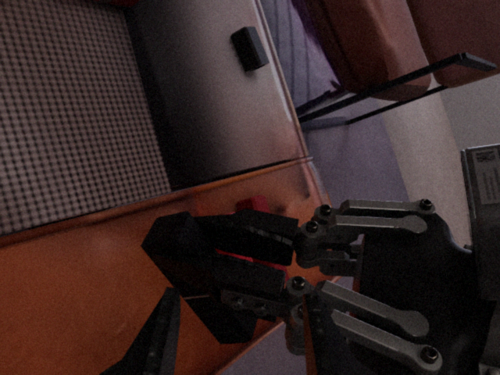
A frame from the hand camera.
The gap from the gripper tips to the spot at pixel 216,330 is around 11.7cm.
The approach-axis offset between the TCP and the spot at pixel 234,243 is 7.8cm.
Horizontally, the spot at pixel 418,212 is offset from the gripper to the right.
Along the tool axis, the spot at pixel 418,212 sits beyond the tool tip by 8.0cm.
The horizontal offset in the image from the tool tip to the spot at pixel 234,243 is 0.5cm to the left.
